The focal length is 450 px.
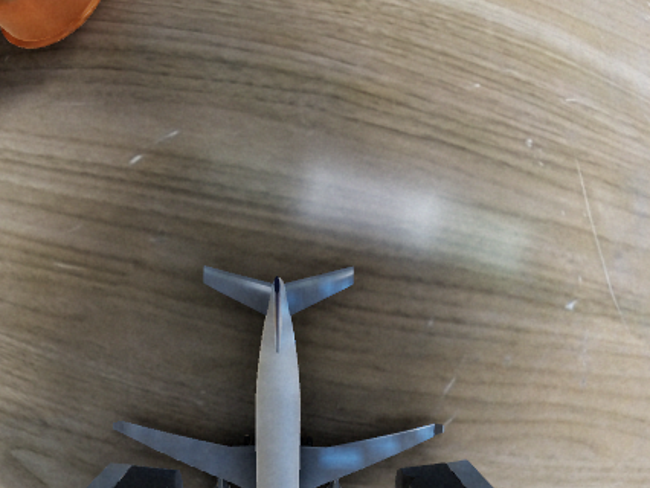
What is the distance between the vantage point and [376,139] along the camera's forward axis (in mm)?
174

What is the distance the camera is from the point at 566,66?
0.608 feet

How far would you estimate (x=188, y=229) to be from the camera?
166 millimetres

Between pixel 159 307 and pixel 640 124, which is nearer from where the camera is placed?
pixel 159 307

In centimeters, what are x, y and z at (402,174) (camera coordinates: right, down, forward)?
(3.1, -2.7, 17.4)

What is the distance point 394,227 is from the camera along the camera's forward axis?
17.3 centimetres

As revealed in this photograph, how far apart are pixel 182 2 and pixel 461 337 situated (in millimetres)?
187

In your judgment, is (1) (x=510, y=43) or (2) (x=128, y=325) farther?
(1) (x=510, y=43)

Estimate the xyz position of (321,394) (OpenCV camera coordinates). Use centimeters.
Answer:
(-0.1, 5.8, 16.7)

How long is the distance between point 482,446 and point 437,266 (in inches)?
3.21

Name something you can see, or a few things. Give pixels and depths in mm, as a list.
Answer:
- toy plane (286, 462): 139 mm

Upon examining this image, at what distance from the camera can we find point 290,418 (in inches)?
5.55

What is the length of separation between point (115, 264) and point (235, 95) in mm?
84

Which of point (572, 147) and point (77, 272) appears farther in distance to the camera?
point (572, 147)

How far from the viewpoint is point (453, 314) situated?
173 millimetres

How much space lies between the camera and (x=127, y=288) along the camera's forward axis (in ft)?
0.533

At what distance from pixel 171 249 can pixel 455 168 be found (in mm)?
118

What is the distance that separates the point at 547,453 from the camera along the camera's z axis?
17.4cm
